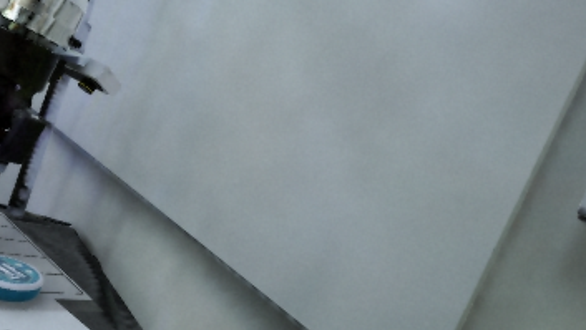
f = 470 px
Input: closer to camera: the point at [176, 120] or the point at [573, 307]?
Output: point at [573, 307]
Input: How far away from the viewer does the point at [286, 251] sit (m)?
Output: 0.38
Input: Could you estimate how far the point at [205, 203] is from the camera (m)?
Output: 0.49
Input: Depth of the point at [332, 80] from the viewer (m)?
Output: 0.41
